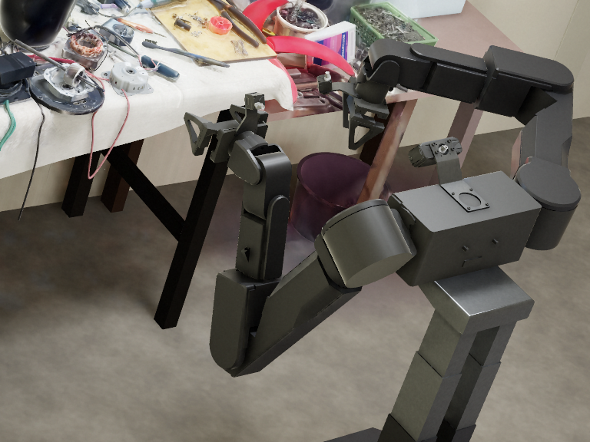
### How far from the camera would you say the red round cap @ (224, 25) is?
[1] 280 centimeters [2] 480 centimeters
2

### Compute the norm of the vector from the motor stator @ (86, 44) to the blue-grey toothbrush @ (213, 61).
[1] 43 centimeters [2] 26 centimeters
2

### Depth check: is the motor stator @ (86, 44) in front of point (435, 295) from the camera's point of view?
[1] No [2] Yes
1

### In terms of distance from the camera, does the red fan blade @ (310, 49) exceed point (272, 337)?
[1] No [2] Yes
2

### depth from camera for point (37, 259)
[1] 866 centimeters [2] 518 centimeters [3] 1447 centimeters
2

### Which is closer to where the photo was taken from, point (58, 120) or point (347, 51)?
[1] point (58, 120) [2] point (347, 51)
1

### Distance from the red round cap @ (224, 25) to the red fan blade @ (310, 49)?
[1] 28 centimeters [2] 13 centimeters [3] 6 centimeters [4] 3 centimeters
1

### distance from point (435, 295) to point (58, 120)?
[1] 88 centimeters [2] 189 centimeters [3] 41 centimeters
1

